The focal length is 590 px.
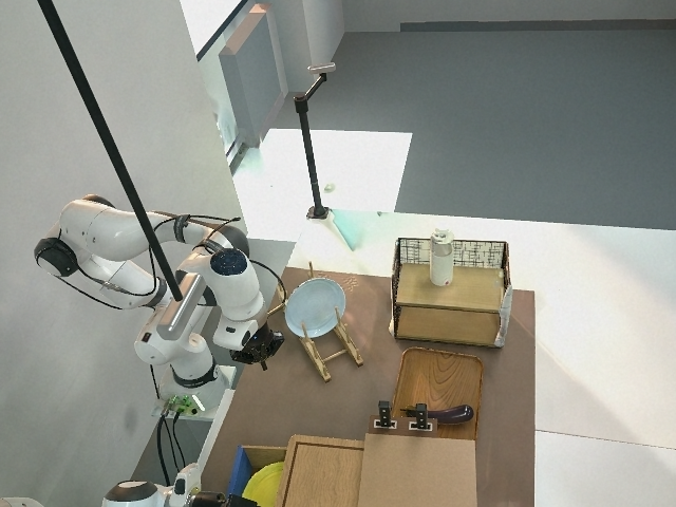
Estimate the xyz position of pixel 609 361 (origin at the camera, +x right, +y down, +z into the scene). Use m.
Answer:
(0.733, 0.292, 1.579)

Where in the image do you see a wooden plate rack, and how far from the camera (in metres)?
(311, 349), 1.655 metres

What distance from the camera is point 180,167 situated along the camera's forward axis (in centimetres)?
247.7

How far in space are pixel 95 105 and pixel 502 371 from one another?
134.9 centimetres

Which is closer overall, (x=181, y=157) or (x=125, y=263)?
(x=125, y=263)

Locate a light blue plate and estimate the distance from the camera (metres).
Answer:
(310, 310), 1.657 metres

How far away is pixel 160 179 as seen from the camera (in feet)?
7.65

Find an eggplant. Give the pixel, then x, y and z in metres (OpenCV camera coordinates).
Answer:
(467, 411), at (0.322, 0.393, 1.459)

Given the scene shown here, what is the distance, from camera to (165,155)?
92.76 inches

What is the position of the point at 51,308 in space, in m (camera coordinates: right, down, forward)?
(-0.876, 0.169, 1.790)

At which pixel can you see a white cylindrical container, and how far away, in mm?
(438, 248), 1520 mm

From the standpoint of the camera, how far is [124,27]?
6.659 feet

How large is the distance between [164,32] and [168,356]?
4.594ft

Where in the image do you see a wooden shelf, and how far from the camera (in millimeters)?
(423, 311), 1742 millimeters

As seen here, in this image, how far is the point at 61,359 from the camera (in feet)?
6.08

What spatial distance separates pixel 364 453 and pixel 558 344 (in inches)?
28.34

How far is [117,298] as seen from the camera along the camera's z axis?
57.54 inches

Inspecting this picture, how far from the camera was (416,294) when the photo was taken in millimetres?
1606

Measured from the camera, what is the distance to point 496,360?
5.300 ft

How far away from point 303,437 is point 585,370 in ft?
2.63

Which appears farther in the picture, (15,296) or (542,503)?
(15,296)

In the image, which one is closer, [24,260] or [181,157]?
[24,260]
